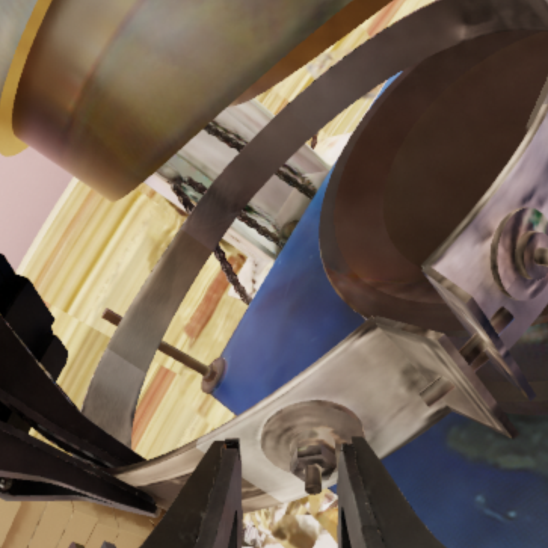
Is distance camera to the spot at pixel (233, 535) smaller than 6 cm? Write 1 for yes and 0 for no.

0

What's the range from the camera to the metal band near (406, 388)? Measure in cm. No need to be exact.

around 10 cm

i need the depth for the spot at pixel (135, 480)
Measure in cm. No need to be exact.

around 14 cm

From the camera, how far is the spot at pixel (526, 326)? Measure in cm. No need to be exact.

around 10 cm

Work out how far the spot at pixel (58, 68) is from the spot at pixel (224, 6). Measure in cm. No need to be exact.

around 4 cm

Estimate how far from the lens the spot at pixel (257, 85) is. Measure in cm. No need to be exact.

around 15 cm

